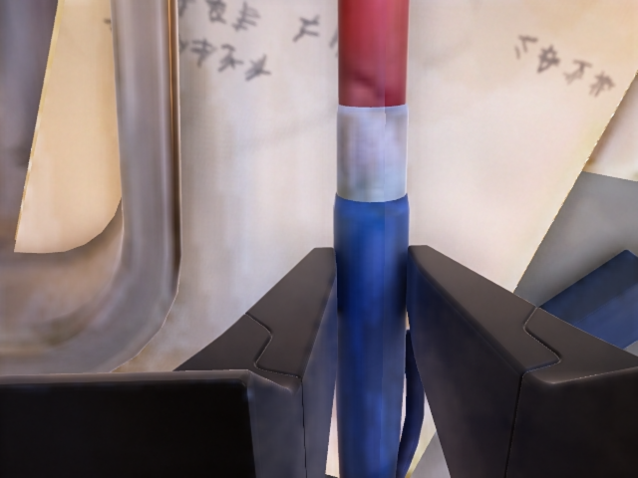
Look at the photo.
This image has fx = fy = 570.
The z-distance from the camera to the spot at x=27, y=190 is 144 mm.
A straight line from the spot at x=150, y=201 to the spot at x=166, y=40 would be 31 mm long.
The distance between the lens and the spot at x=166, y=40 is 101 mm.
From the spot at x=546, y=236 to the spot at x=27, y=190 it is 137 mm.
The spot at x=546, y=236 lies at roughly 156 mm from the camera.
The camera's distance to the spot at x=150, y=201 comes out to 112 mm.
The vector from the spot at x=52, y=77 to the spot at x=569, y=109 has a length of 124 mm.
